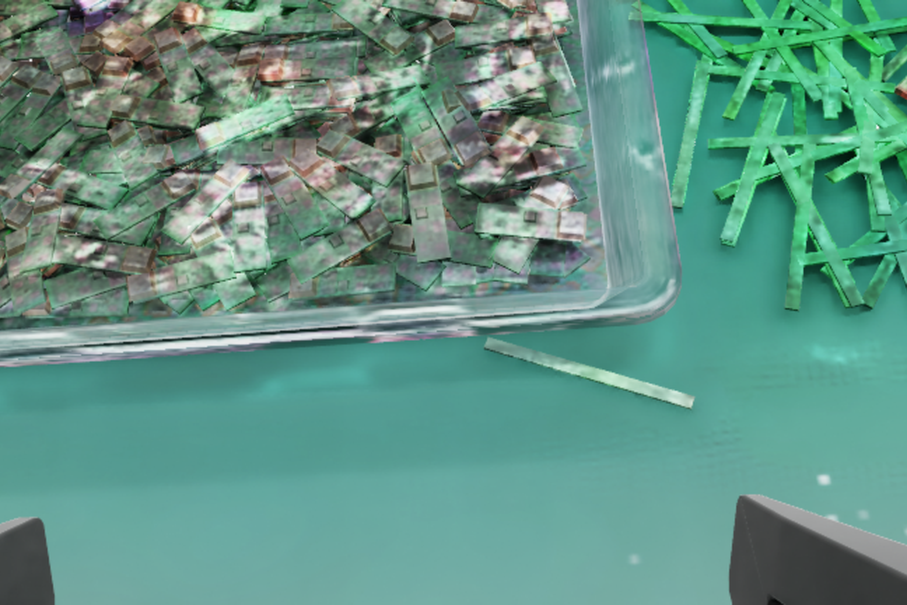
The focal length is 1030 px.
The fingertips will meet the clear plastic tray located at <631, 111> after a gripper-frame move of 63 millimeters right, 25 millimeters up and 195 millimeters forward.
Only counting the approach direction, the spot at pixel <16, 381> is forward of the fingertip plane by 178 millimeters.
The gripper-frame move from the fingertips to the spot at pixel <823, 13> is 138 millimeters right, 49 millimeters up and 252 millimeters forward.
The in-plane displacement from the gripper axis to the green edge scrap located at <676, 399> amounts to 72 millimeters right and 47 millimeters down.
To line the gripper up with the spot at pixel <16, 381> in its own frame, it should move 126 millimeters left and 56 millimeters down.
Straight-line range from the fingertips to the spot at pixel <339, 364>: 177 millimeters.
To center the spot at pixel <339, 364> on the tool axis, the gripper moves 24 millimeters left and 46 millimeters down.
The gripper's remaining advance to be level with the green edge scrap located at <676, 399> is 146 millimeters.
